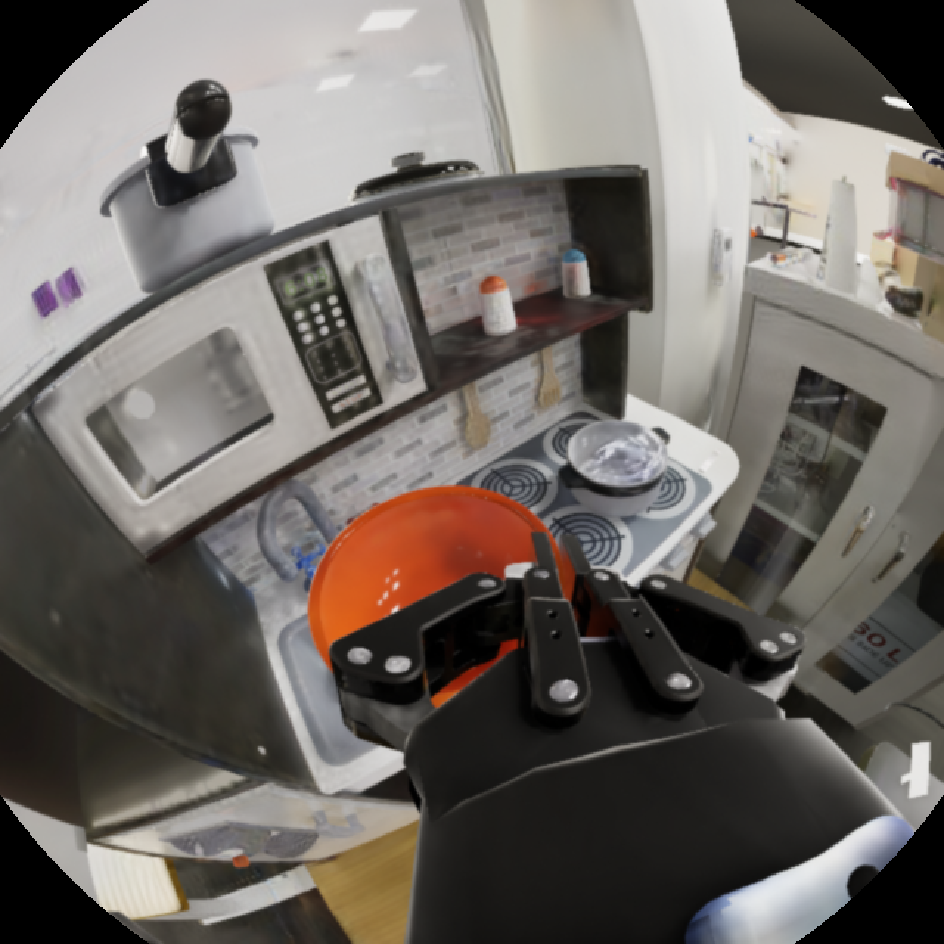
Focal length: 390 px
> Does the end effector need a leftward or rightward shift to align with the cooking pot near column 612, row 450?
Right.
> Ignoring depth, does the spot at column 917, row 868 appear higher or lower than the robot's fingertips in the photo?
Lower.
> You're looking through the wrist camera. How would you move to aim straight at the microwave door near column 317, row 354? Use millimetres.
Left: 146mm, up: 96mm.
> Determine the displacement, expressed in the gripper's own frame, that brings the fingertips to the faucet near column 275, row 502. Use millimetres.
Left: 212mm, down: 24mm, forward: 139mm.
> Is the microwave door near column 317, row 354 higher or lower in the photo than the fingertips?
Higher.
